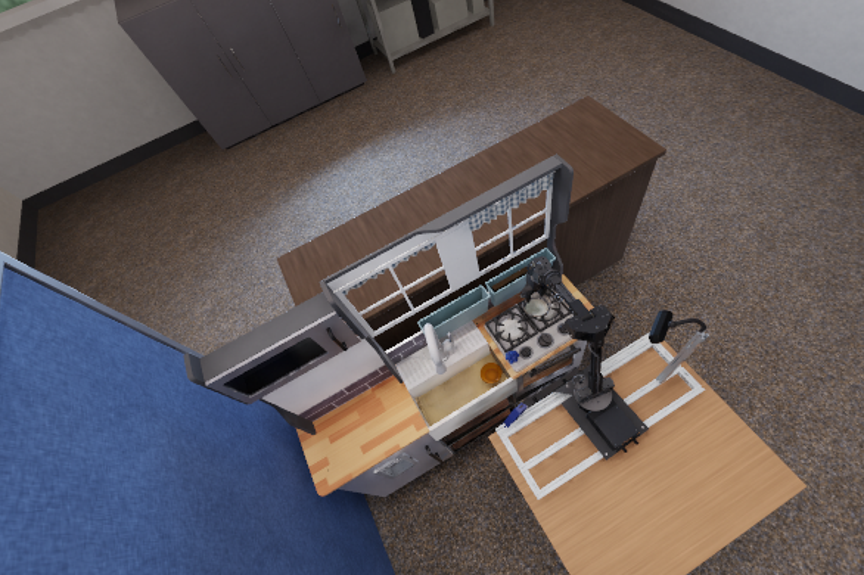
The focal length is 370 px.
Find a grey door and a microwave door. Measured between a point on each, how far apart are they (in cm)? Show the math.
Grey door: at (401, 463), depth ≈ 140.2 cm
Microwave door: at (252, 381), depth ≈ 89.7 cm
Offset in the image plane ≈ 46.7 cm
Depth offset = 140.2 - 89.7 = 50.5 cm
Distance = √(offset in the image plane² + depth offset²) = √(46.7² + 50.5²) = 68.8 cm
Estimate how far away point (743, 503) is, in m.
0.993
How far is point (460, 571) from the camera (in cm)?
146.7
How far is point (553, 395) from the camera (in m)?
1.184
